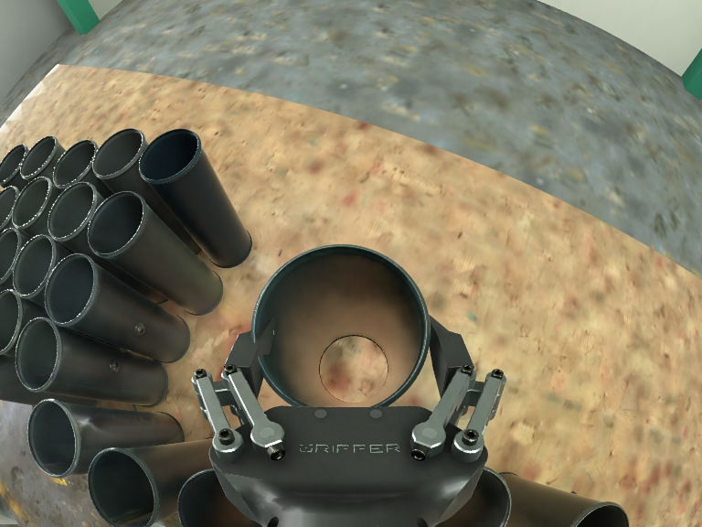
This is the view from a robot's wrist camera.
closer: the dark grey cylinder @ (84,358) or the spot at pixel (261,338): spot at pixel (261,338)
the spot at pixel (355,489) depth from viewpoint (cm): 9.1
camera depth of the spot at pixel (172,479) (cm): 28.6
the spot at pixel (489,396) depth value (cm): 11.9
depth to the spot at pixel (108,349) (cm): 40.4
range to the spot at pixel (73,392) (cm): 32.6
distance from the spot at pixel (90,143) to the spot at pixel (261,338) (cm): 48.5
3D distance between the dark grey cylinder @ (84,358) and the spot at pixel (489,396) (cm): 43.5
